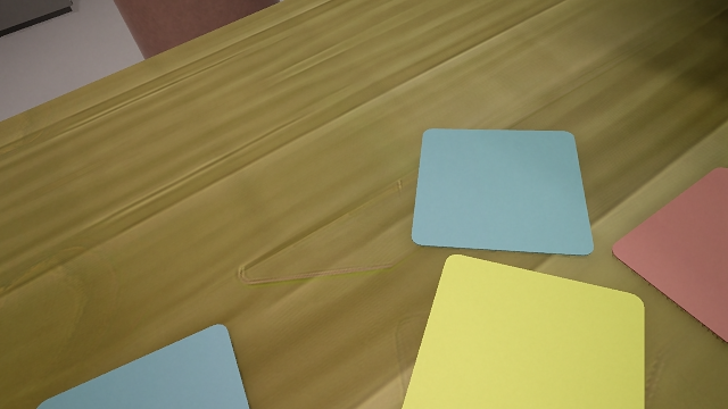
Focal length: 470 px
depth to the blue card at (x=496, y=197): 0.227 meters
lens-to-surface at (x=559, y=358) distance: 0.175 meters
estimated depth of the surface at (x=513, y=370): 0.174 meters
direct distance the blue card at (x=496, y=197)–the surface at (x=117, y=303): 0.182 meters
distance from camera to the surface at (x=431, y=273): 0.206 meters
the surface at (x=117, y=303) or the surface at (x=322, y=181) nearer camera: the surface at (x=117, y=303)
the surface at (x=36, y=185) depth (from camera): 0.273 meters
